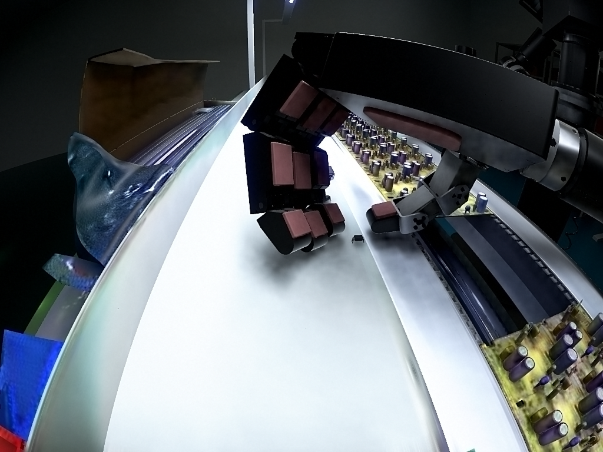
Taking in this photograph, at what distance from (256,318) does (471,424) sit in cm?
15.2

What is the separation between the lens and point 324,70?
14.0 centimetres

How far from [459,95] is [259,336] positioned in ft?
0.58

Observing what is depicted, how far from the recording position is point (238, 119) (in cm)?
72.3

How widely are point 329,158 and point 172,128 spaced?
1.247ft

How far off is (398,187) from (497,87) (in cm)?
26.2

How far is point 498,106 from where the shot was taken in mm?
98

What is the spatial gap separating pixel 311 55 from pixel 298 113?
0.142ft

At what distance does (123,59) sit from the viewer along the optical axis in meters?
0.26

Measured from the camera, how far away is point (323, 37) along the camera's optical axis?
0.14m

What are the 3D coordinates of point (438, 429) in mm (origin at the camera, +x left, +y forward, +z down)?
(-72, 104, 107)

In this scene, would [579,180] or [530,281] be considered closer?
[579,180]

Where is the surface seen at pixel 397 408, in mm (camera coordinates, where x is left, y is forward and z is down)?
(-51, 119, 98)

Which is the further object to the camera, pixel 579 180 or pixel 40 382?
pixel 40 382

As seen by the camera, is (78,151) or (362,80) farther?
(78,151)

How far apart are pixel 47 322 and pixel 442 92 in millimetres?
540

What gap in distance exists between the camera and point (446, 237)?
47.8 centimetres

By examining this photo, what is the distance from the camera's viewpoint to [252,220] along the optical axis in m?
0.28

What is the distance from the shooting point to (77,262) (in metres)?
0.21

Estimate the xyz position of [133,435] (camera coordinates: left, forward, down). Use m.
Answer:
(0.090, 0.097, 0.112)

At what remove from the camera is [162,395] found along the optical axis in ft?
0.40

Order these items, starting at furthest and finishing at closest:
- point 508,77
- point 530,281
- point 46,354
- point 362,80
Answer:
point 530,281, point 46,354, point 362,80, point 508,77

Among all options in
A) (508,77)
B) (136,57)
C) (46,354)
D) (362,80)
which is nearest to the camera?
(508,77)
